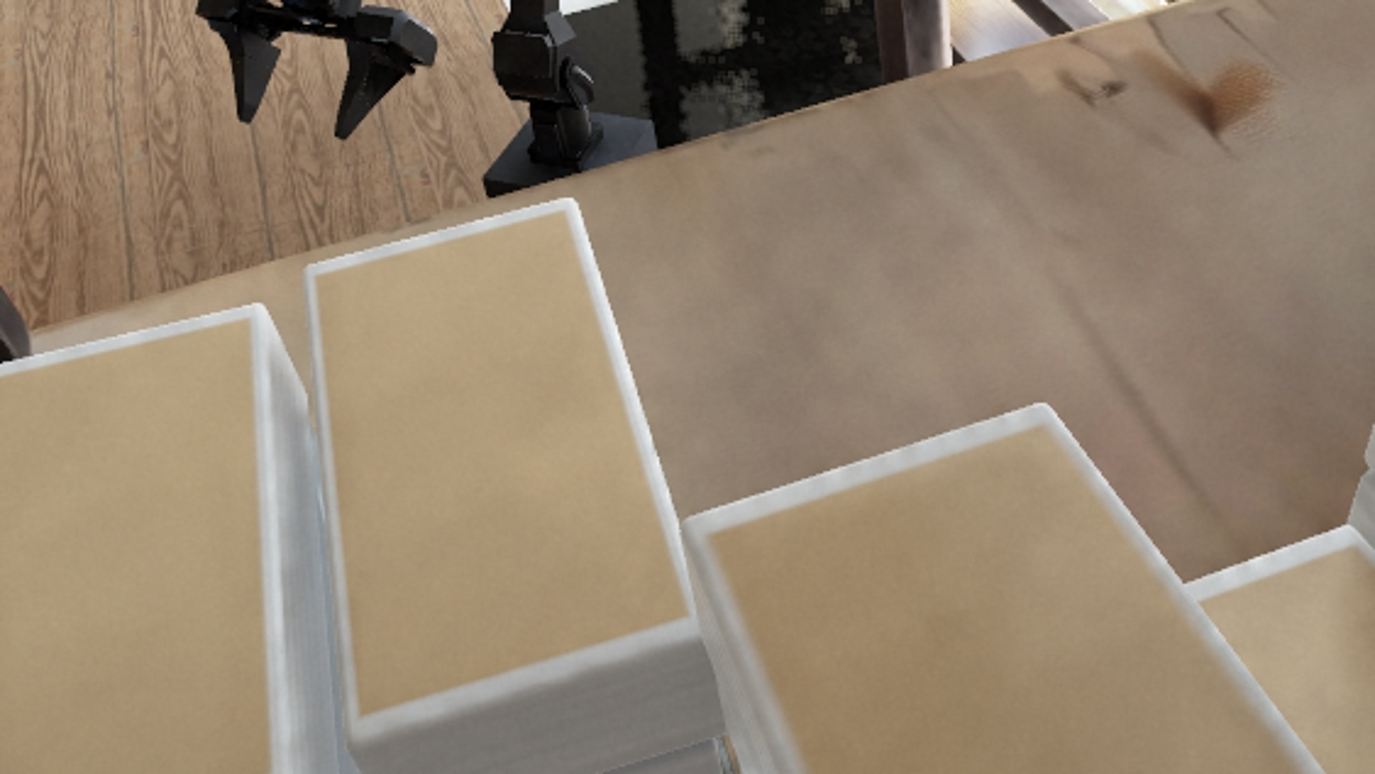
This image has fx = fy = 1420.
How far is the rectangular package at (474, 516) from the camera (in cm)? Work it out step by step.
Real size ≈ 9.1 cm
Opposite edges: (327, 555), (661, 468)
Size in pixels = sqrt((661 - 327)^2 + (555 - 468)^2) = 345 px
Distance from the camera = focal length * real size / size in pixels = 1420 * 9.1 / 345 = 37.5 cm
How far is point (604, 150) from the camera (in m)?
1.541
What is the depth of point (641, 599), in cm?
35.8
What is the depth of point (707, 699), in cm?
36.5
